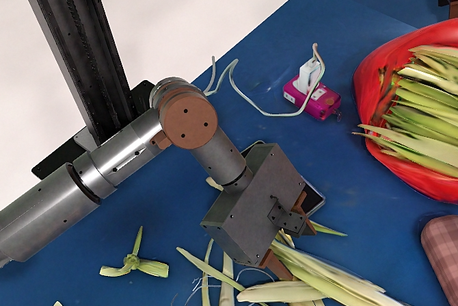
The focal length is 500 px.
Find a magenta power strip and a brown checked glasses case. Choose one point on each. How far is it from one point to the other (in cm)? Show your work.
Magenta power strip: at (321, 102), depth ≈ 92.0 cm
Brown checked glasses case: at (453, 257), depth ≈ 71.0 cm
Offset in the image plane ≈ 29.2 cm
Depth offset = 92.0 − 71.0 = 21.0 cm
Straight-line distance = √(offset in the image plane² + depth offset²) = √(29.2² + 21.0²) = 36.0 cm
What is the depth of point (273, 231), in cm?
65.9
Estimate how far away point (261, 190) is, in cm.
64.7
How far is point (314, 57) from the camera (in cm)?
88.0
